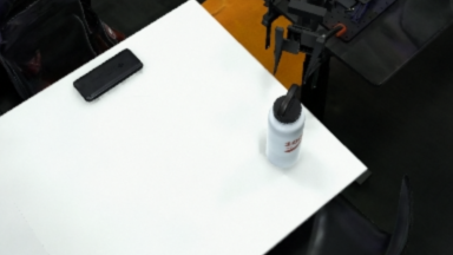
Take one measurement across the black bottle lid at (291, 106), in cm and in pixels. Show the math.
True size ~ 7.0 cm
Opposite edges: (280, 95), (300, 115)
Apparent size = sqrt((300 - 280)**2 + (115 - 95)**2) = 28 px
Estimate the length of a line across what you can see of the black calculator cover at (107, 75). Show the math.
True size ~ 19.0 cm
Opposite edges: (80, 92), (136, 57)
Apparent size = sqrt((136 - 80)**2 + (92 - 57)**2) = 66 px
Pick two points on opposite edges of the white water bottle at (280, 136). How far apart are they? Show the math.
True size ~ 8.8 cm
Opposite edges: (266, 136), (301, 138)
Apparent size = sqrt((301 - 266)**2 + (138 - 136)**2) = 35 px
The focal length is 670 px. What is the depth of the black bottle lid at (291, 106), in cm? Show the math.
Depth = focal length * true size / apparent size = 670 * 7.0 / 28 = 167.5 cm
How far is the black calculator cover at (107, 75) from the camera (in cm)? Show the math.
Depth = focal length * true size / apparent size = 670 * 19.0 / 66 = 192.9 cm
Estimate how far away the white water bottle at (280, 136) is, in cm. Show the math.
Depth = focal length * true size / apparent size = 670 * 8.8 / 35 = 168.5 cm
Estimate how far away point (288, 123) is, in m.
1.58
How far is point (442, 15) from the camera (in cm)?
192.6
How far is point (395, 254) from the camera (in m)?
1.56
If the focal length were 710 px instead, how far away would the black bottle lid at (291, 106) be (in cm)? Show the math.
Depth = focal length * true size / apparent size = 710 * 7.0 / 28 = 177.5 cm
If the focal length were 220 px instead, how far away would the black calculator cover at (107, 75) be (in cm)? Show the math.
Depth = focal length * true size / apparent size = 220 * 19.0 / 66 = 63.3 cm
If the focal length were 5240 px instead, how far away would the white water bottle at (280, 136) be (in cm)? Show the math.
Depth = focal length * true size / apparent size = 5240 * 8.8 / 35 = 1317.5 cm
